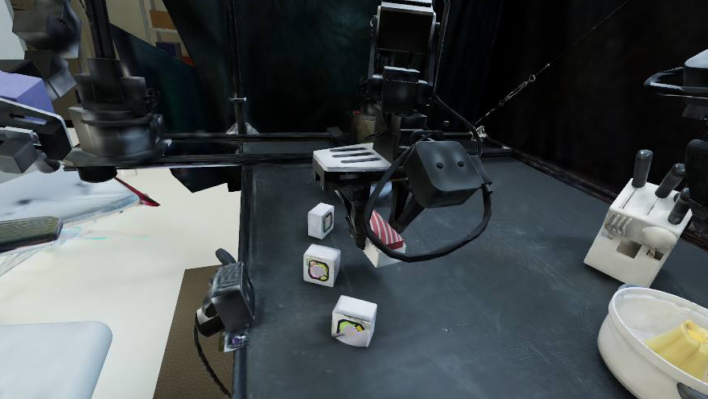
| depth at the white sushi slice located at (349,325) | 0.285 metres |
| spatial distance the spot at pixel (463,101) to the spot at pixel (509,171) | 0.316 metres |
| depth to the toy kitchen knife located at (668,183) | 0.334 metres |
| the spot at pixel (361,135) distance from lens | 0.735 metres |
